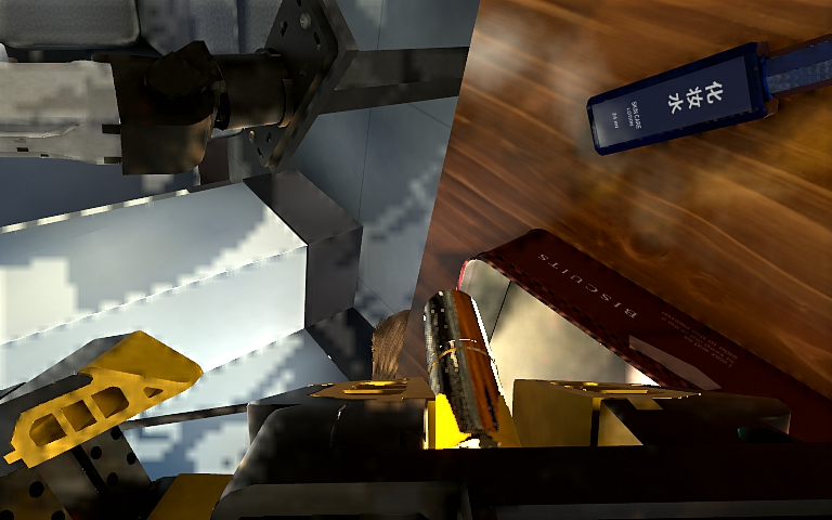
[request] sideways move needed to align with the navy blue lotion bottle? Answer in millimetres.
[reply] 104 mm right.
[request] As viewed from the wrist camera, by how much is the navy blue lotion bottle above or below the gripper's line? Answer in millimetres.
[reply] 94 mm up.
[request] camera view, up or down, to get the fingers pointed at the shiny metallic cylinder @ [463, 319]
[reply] Up.
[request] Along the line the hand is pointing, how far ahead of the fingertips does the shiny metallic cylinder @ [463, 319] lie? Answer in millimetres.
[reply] About 29 mm.
